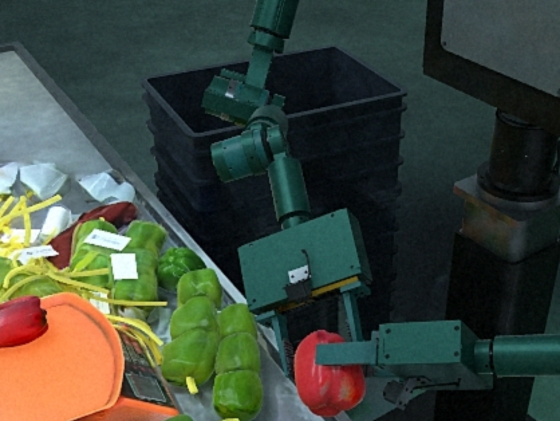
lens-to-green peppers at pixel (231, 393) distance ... 1.12 metres
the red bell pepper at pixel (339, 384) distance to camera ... 0.83 metres
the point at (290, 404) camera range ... 1.19 metres
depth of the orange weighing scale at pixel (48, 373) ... 1.13 metres
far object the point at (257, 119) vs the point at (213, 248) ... the point at (213, 248)
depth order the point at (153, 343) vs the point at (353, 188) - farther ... the point at (353, 188)
